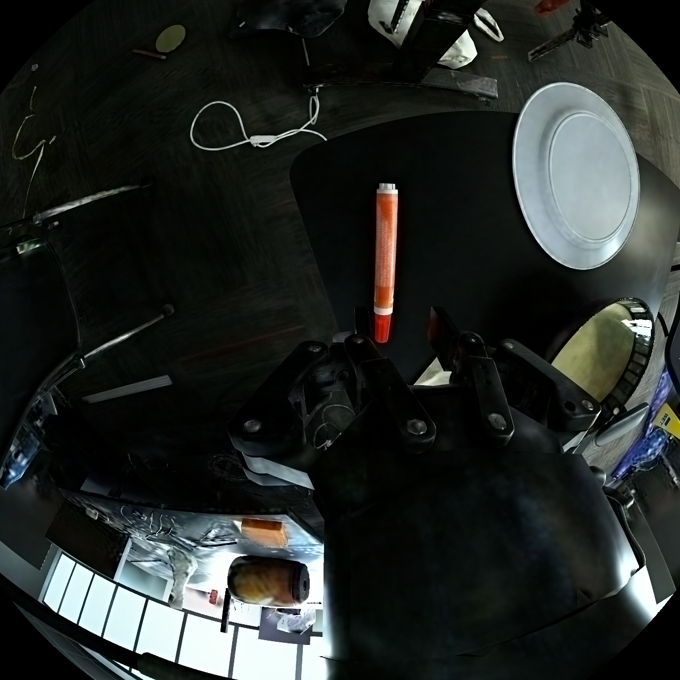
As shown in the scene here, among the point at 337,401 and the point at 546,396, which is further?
the point at 337,401

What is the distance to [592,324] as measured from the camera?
23.8 cm

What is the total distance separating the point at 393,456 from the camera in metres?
0.074

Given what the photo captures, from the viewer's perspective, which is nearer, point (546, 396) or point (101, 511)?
point (546, 396)

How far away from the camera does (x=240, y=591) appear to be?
2.548 ft

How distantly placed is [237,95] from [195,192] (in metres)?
0.359

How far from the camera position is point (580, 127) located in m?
0.139

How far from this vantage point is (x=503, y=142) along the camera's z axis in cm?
17.0

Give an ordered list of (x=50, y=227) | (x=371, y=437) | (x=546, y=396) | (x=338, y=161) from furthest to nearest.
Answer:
(x=50, y=227) → (x=338, y=161) → (x=546, y=396) → (x=371, y=437)

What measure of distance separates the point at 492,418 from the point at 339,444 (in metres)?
0.046

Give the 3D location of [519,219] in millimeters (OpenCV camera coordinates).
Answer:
(157, -105, 203)

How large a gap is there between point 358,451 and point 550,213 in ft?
0.832

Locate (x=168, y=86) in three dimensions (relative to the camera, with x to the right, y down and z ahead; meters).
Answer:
(-0.592, -0.874, 0.595)

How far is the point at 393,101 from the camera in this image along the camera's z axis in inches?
26.24

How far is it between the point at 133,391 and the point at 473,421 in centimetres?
168.5

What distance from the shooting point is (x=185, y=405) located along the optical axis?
1299 mm

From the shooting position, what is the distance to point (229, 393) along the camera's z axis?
1.243 meters
